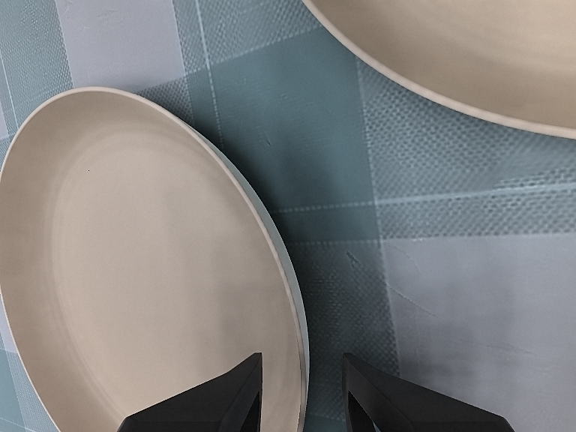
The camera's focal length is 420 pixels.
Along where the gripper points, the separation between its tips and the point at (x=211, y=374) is 0.038 m.
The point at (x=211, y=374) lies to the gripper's left.
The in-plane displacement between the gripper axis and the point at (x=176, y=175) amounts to 0.054 m to the left and 0.064 m up.
